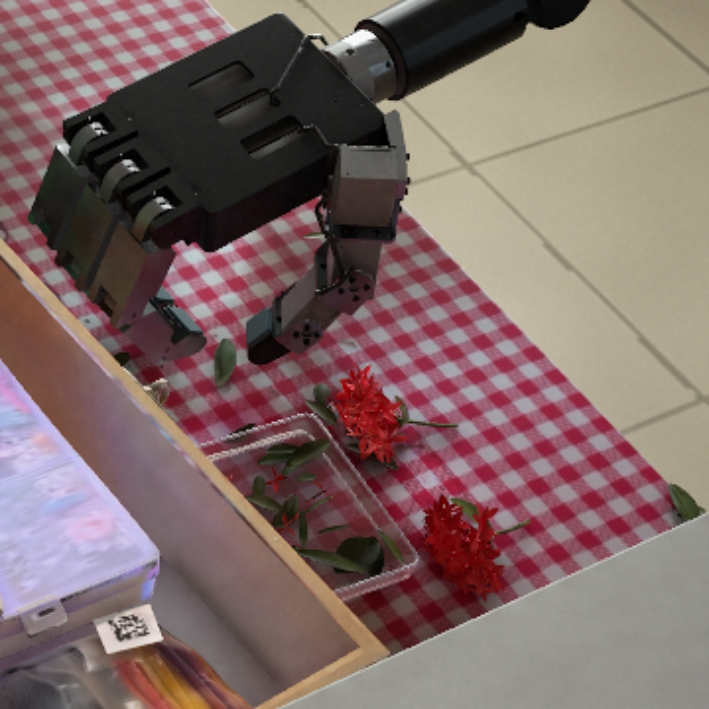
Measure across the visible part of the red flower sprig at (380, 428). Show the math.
True size: about 4.1 cm
Edge pixels: (359, 460), (401, 399)
Size in the image = sqrt((401 - 359)^2 + (460 - 399)^2) = 74 px
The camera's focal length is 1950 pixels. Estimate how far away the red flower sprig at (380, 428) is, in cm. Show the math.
Depth = focal length * true size / size in the image = 1950 * 4.1 / 74 = 108.0 cm
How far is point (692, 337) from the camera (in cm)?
232.3
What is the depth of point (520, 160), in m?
2.53
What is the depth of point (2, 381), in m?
0.94
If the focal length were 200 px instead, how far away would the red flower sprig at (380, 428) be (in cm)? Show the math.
Depth = focal length * true size / size in the image = 200 * 4.1 / 74 = 11.1 cm
